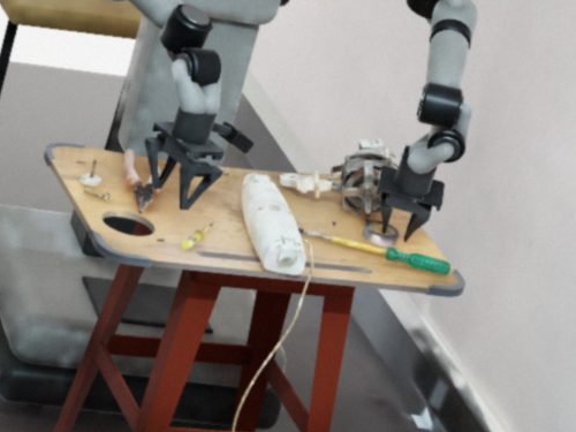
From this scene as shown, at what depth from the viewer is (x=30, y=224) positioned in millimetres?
5178

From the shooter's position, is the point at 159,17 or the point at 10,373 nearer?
the point at 159,17

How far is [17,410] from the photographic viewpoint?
4.95 m

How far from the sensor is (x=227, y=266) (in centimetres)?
441.5

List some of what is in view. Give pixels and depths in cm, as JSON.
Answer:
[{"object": "black insulation tape roll", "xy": [393, 234], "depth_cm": 464.9}, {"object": "grey motor", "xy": [369, 152], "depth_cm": 473.9}, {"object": "pink handled pliers", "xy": [134, 181], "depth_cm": 457.4}, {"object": "green handled screwdriver", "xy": [432, 263], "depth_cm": 458.1}, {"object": "white plastic housing", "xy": [285, 257], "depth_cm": 445.8}]

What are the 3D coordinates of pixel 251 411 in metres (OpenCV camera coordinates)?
(-0.060, 0.323, 4.940)

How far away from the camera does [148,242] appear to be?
441.9cm

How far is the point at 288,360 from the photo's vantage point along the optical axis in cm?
539.8

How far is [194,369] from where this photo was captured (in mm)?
4944

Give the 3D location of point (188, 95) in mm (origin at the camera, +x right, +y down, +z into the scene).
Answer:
(-145, -176, 4343)

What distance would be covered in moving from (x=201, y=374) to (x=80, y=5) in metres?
0.86

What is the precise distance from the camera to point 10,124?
6.06 m

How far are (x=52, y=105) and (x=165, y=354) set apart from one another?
1789 millimetres

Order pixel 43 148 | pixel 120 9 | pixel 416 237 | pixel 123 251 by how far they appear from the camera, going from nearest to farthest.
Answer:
pixel 123 251
pixel 416 237
pixel 120 9
pixel 43 148

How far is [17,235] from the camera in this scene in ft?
16.80

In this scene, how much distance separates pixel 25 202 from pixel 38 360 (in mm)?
906

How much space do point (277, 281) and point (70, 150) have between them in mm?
409

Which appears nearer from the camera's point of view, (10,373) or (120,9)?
(10,373)
